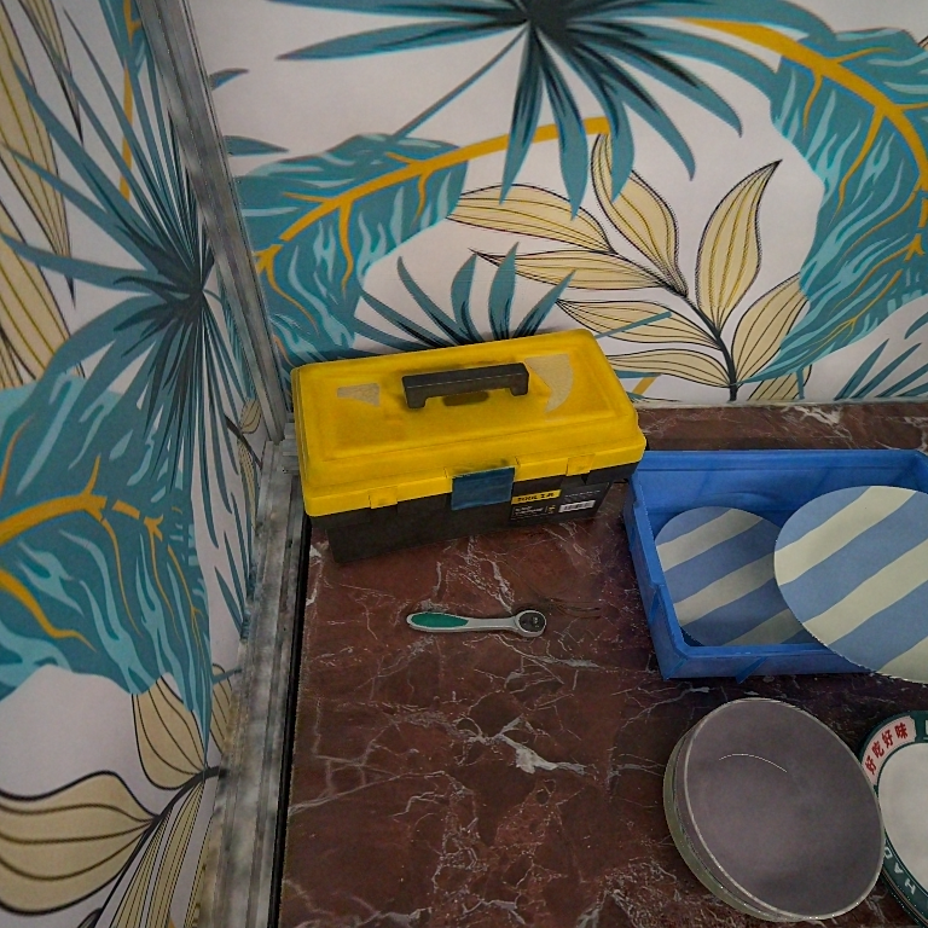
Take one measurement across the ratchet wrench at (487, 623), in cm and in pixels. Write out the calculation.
Physical size ≈ 14.8 cm
Edge pixels: (407, 623), (545, 623)
Apparent size = 545 - 407 = 138 px
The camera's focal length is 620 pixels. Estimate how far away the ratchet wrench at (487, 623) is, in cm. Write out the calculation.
Depth = focal length * physical size / apparent size = 620 * 14.8 / 138 = 66.5 cm
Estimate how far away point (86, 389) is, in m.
0.37
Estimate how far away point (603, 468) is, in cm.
65.1
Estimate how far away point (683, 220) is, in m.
0.70
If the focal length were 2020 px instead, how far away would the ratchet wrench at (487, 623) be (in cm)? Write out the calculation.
Depth = focal length * physical size / apparent size = 2020 * 14.8 / 138 = 216.6 cm
